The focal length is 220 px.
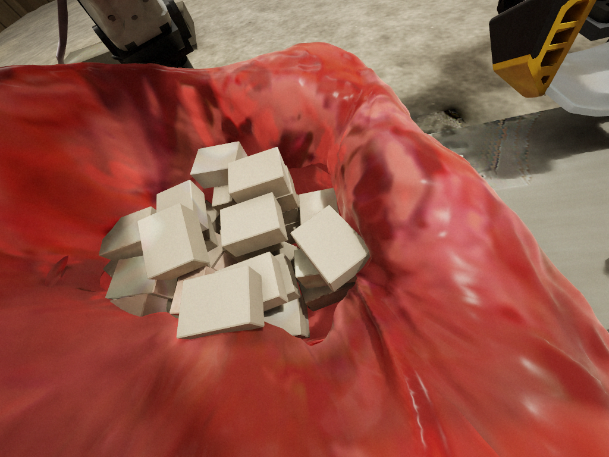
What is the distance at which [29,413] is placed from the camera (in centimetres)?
7.7

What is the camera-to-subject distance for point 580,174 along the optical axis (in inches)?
7.23

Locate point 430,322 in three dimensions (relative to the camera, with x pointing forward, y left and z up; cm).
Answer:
(7.5, -4.2, -3.2)

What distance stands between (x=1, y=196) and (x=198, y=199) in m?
0.089

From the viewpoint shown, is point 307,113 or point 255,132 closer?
point 307,113

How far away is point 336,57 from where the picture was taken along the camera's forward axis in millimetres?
150

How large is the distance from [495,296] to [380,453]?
2.29 inches

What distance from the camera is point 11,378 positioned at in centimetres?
8.3

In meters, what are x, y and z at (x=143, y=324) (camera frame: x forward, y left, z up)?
(0.124, 0.089, -0.053)

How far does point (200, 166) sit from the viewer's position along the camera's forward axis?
0.546ft

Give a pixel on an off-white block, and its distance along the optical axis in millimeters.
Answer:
(204, 315), 102 millimeters

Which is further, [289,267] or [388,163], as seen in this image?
[289,267]

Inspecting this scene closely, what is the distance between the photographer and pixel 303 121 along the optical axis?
0.468 ft

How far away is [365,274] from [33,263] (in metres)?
0.183

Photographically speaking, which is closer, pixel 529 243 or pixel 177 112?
pixel 529 243

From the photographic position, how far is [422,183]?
0.277 feet

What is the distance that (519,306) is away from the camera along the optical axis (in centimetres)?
7.2

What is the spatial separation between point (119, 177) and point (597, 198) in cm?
35.0
